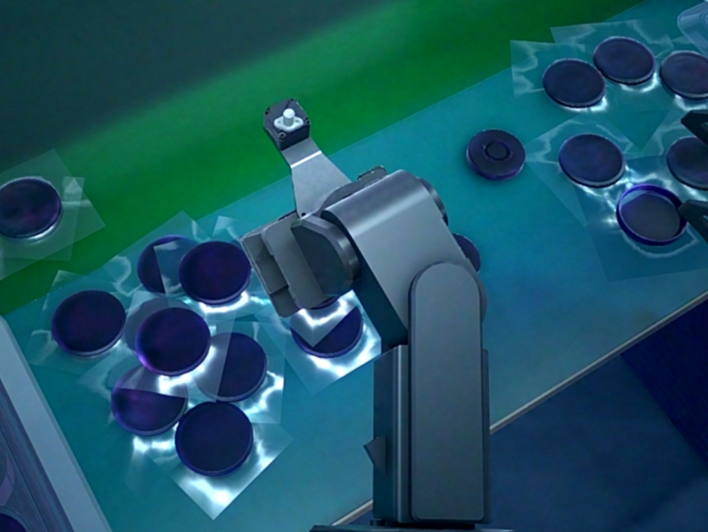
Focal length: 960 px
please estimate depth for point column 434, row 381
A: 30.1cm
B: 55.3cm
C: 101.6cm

B

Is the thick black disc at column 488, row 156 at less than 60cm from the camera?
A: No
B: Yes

A

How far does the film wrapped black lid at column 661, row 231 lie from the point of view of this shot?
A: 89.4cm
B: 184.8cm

A

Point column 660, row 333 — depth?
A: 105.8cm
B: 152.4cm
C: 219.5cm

B

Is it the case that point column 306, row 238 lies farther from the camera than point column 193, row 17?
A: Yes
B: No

B

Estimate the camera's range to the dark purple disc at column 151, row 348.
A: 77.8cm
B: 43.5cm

A

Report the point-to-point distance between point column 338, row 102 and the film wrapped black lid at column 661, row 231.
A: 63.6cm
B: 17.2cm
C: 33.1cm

C

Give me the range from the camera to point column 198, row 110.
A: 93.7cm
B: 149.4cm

A

